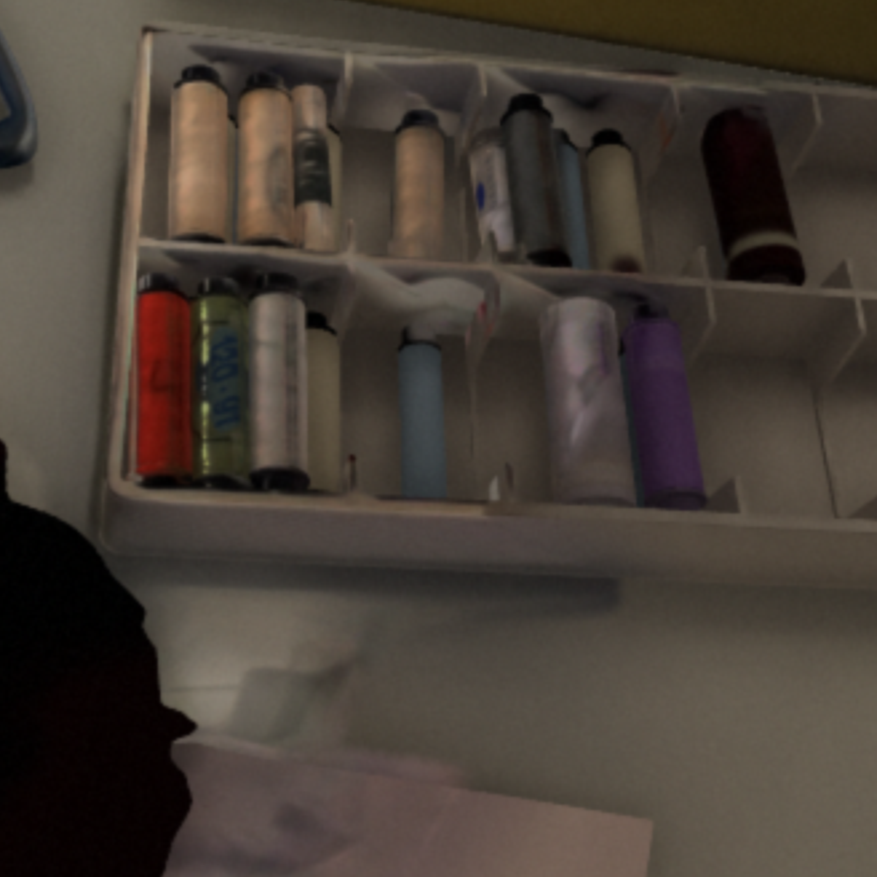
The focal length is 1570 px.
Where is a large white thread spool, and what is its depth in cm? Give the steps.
Location: (584, 322)
Edges: (545, 409), (622, 400)
Size in the image = √((622 − 545)² + (409 − 400)²) = 78 px
Actual size ≈ 1.9 cm
Distance = focal length × actual size ÷ size in the image = 1570 × 1.9 ÷ 78 = 38.2 cm
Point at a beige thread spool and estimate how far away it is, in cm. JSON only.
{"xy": [410, 225], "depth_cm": 41.9}
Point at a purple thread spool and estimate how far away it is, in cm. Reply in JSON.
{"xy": [661, 437], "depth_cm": 38.7}
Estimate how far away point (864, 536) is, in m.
0.374
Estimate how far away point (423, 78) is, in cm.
43.8
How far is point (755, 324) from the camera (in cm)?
42.1
